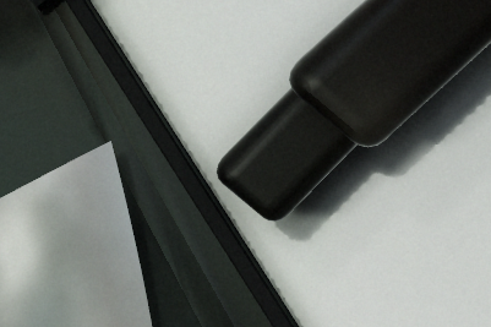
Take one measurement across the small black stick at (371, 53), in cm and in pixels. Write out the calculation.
True size ≈ 1.9 cm
Edges: (341, 20), (421, 107)
Size in pixels = √((421 − 341)² + (107 − 20)²) = 118 px
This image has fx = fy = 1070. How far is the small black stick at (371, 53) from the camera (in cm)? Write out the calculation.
Distance from the camera = focal length × true size / size in pixels = 1070 × 1.9 / 118 = 17.2 cm
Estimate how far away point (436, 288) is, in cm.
17.8
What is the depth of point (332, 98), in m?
0.17
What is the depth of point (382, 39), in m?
0.17
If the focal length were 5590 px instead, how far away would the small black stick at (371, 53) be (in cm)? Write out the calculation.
Distance from the camera = focal length × true size / size in pixels = 5590 × 1.9 / 118 = 90.0 cm
